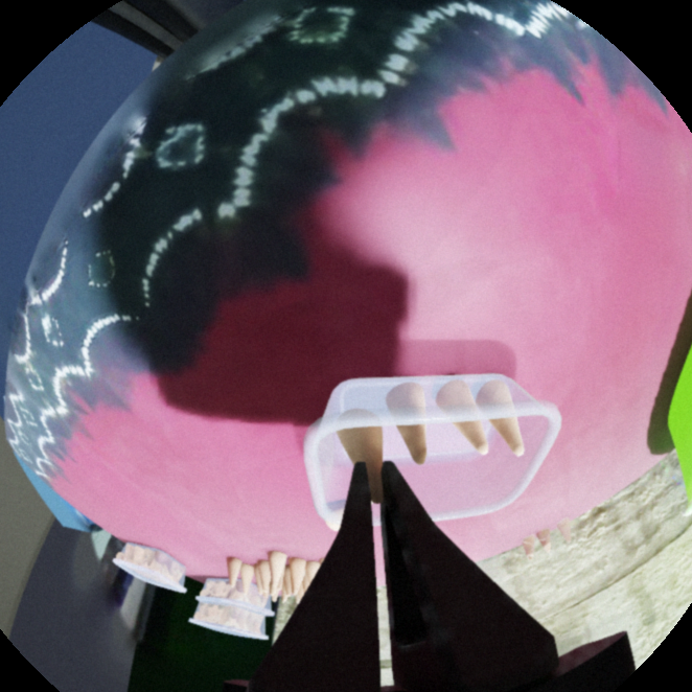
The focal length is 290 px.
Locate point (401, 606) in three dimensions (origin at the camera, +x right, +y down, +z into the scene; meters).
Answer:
(0.018, 0.078, 0.063)

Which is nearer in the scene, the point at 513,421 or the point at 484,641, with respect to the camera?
the point at 484,641

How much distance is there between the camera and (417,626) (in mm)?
58

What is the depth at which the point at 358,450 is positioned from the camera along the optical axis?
10.1 cm

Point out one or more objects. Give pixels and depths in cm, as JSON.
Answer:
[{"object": "tan incense cone", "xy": [510, 428], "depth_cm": 10.7}, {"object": "filled clear container", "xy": [168, 562], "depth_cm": 26.2}]

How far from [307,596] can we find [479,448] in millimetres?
84

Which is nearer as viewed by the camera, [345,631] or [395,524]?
[345,631]

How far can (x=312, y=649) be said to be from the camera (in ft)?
0.090

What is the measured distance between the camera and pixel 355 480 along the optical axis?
79 mm

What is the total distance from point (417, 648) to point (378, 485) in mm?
56

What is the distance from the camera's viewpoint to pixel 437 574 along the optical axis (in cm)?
4.3

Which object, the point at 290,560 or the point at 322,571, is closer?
the point at 322,571

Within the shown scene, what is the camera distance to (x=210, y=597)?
0.886ft

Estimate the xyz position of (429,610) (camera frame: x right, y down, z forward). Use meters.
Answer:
(0.016, 0.049, 0.038)

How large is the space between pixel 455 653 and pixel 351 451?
0.264 feet

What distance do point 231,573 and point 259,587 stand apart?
35 mm

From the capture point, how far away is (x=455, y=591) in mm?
38

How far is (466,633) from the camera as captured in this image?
2.8cm
